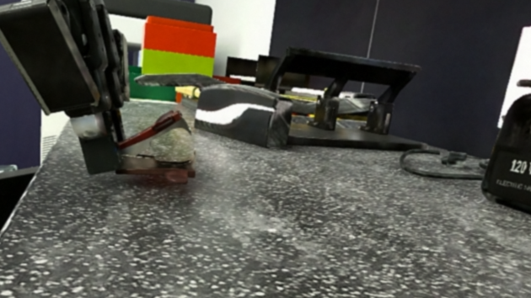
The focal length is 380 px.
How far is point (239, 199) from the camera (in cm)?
25.2
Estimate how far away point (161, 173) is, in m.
0.252
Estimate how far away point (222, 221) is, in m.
0.210
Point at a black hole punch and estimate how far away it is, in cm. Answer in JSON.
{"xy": [383, 115], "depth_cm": 64.7}
